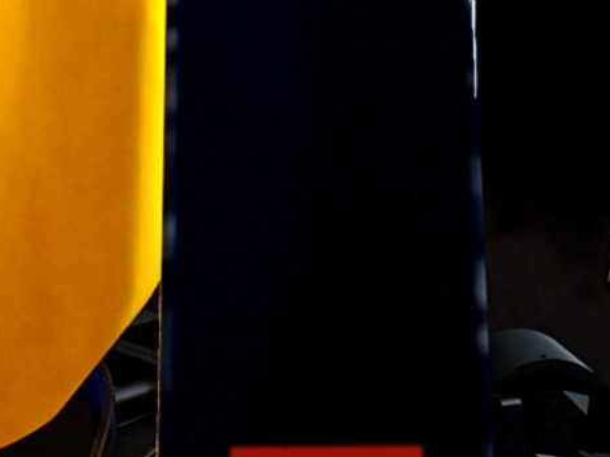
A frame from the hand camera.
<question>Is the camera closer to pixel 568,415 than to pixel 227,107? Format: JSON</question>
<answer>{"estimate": false}</answer>
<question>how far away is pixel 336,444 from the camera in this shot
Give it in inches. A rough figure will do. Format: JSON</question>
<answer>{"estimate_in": 5}</answer>
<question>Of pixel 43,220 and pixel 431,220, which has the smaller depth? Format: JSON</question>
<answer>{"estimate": "pixel 431,220"}</answer>
